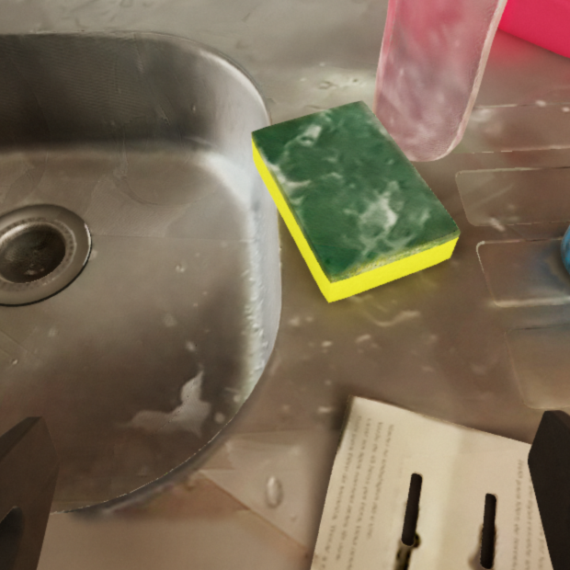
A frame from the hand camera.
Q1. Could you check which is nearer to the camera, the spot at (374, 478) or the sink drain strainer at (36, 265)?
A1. The spot at (374, 478).

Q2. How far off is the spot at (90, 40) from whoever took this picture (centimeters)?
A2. About 43.0 centimeters.

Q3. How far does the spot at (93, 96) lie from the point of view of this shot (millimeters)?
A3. About 467 millimeters.

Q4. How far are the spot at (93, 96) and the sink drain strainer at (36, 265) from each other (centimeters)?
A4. About 14.7 centimeters.

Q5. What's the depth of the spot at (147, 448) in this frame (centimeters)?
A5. About 35.2 centimeters.

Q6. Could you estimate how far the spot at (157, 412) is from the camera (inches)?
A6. About 14.4 inches.

